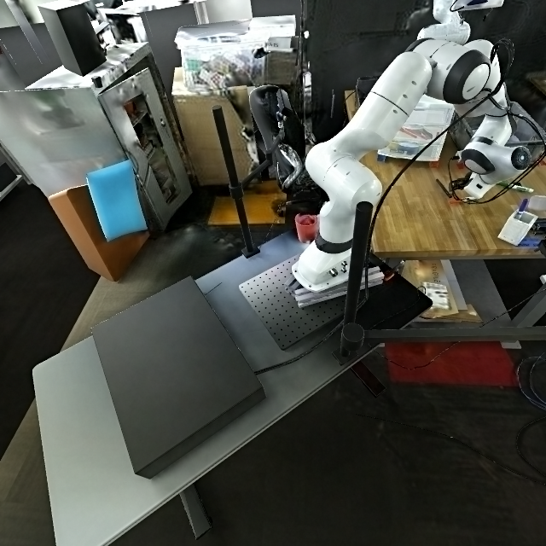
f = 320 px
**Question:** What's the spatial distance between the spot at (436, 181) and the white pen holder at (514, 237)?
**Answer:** 438 millimeters

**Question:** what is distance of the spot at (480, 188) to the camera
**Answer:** 1095 millimeters

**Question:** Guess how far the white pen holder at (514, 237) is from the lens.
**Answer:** 1142 millimeters

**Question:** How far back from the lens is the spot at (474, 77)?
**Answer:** 674 millimeters

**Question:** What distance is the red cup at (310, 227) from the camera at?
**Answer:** 1204 millimeters

